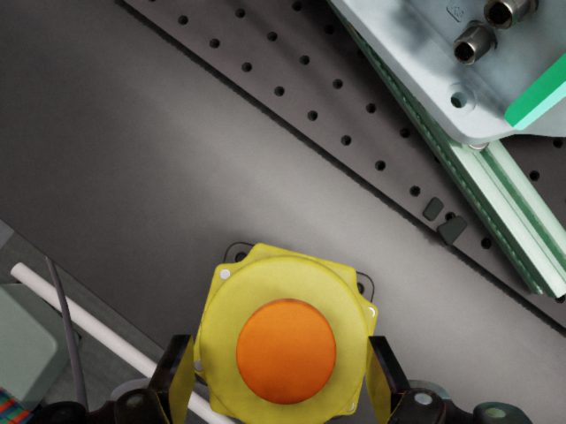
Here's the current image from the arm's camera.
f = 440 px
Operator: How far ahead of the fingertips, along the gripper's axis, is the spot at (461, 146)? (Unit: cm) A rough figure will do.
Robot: 8 cm
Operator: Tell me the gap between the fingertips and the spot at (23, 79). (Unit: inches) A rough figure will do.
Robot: 9 in
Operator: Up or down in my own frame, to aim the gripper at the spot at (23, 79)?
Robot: Up
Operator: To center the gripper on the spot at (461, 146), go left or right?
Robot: Right
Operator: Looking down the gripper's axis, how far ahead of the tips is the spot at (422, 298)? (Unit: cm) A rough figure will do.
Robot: 8 cm
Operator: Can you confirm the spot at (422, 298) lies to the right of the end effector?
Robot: Yep
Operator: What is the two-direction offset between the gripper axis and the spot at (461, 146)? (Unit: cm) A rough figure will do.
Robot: Right: 10 cm, up: 8 cm
